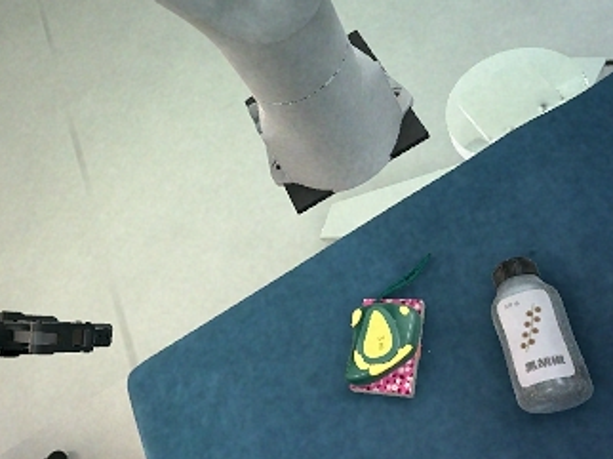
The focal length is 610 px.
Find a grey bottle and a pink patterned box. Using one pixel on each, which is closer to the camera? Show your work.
Grey bottle: pixel (537, 347), depth ≈ 48.7 cm
Pink patterned box: pixel (400, 378), depth ≈ 56.6 cm
Comparison: 48.7 < 56.6
Answer: grey bottle
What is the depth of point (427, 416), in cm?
55.7
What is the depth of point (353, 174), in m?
0.676
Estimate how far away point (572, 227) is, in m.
0.574
